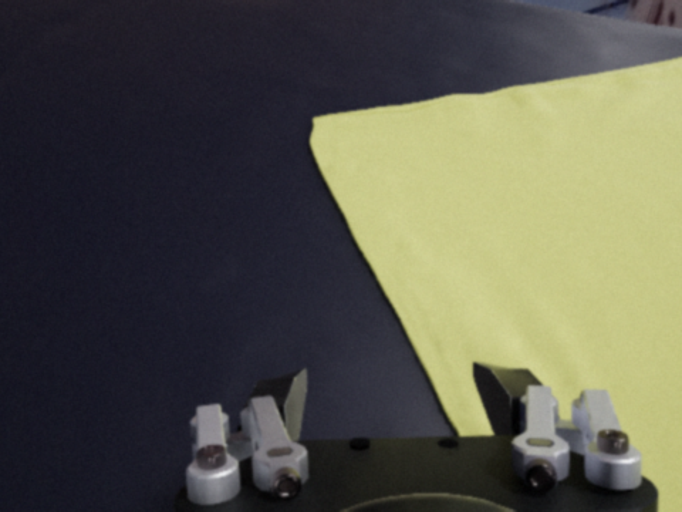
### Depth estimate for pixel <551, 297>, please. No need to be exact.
0.32 metres.

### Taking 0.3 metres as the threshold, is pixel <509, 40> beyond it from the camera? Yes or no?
Yes.

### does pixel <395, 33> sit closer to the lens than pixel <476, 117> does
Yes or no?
No.

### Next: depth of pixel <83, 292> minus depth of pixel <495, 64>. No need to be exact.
-0.17 metres.

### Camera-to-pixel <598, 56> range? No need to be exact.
0.50 metres.

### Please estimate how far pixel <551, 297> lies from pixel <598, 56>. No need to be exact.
0.29 metres.

